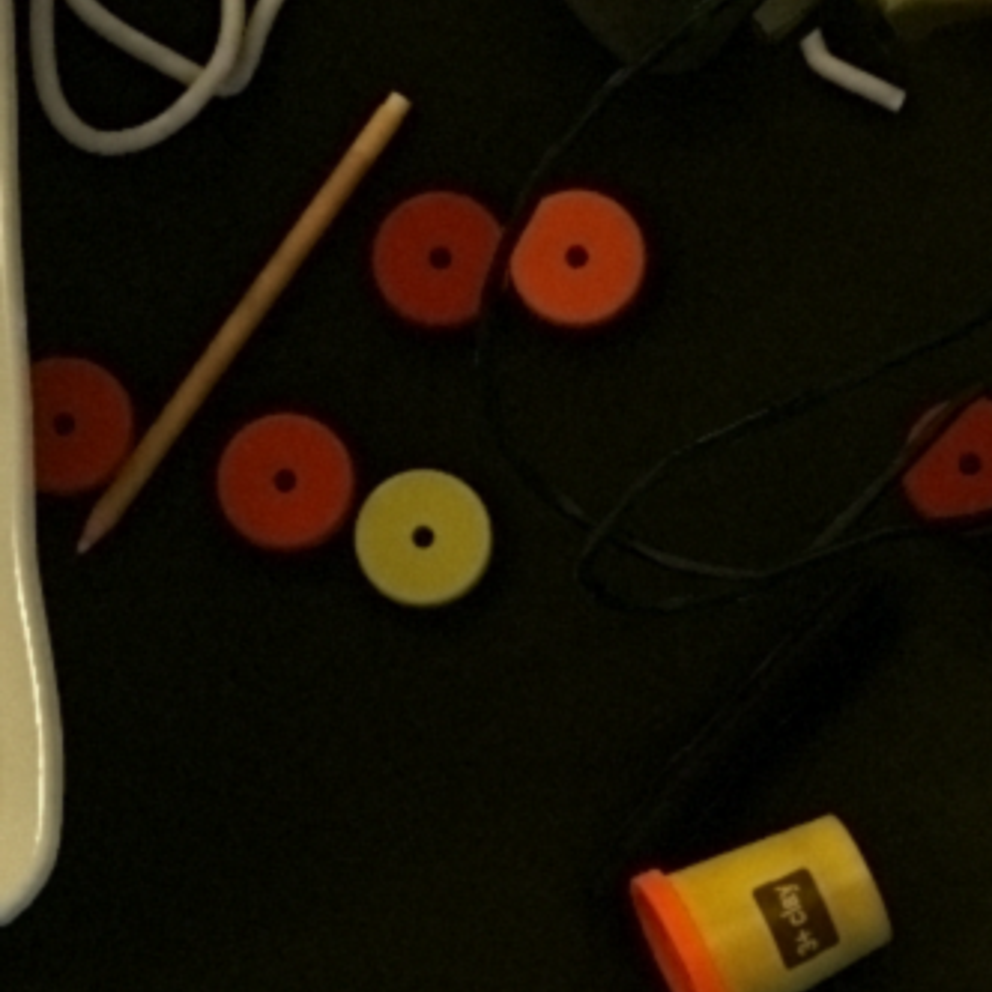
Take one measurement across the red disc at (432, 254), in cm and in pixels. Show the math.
Actual size ≈ 3.8 cm
Endpoints: (412, 325), (450, 191)
Apparent size = sqrt((450 - 412)^2 + (325 - 191)^2) = 139 px
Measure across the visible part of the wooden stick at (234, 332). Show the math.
Actual size ≈ 15.4 cm
Endpoints: (72, 561), (403, 97)
Apparent size = sqrt((403 - 72)^2 + (561 - 97)^2) = 570 px
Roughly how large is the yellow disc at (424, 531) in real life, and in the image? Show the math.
Actual size ≈ 3.7 cm
Endpoints: (424, 469), (424, 608)
Apparent size = 608 - 469 = 139 px
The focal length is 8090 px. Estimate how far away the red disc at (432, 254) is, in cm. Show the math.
Depth = focal length * actual size / apparent size = 8090 * 3.8 / 139 = 221.2 cm
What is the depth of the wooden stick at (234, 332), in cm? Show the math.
Depth = focal length * actual size / apparent size = 8090 * 15.4 / 570 = 218.6 cm
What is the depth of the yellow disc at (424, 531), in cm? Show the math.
Depth = focal length * actual size / apparent size = 8090 * 3.7 / 139 = 215.3 cm
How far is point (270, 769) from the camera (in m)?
2.18
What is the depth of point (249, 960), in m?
2.17
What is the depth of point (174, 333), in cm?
218.9
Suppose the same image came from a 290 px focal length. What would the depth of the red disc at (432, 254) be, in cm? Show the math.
Depth = focal length * actual size / apparent size = 290 * 3.8 / 139 = 7.9 cm
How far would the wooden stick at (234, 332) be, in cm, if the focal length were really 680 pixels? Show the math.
Depth = focal length * actual size / apparent size = 680 * 15.4 / 570 = 18.4 cm
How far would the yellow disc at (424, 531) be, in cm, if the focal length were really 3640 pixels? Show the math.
Depth = focal length * actual size / apparent size = 3640 * 3.7 / 139 = 96.9 cm
